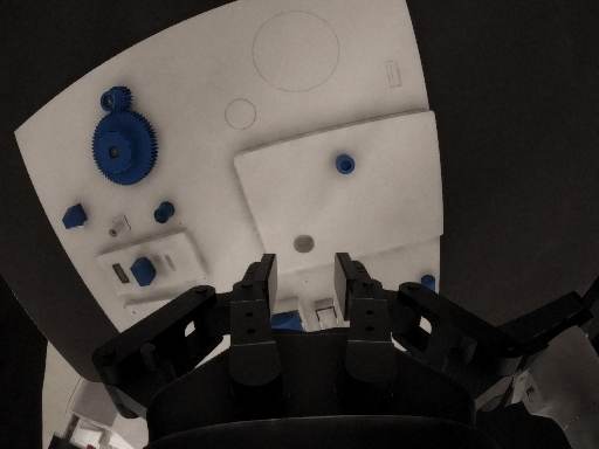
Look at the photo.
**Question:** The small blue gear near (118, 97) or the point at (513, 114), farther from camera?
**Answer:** The point at (513, 114)

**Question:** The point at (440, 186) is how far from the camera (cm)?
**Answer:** ~20.8 cm

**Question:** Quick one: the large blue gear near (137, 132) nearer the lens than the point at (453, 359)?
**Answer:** Nope

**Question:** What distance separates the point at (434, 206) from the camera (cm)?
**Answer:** ~21.6 cm

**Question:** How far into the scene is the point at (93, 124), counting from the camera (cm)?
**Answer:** ~19.3 cm

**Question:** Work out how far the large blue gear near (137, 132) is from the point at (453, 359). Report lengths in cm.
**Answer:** ~23.6 cm

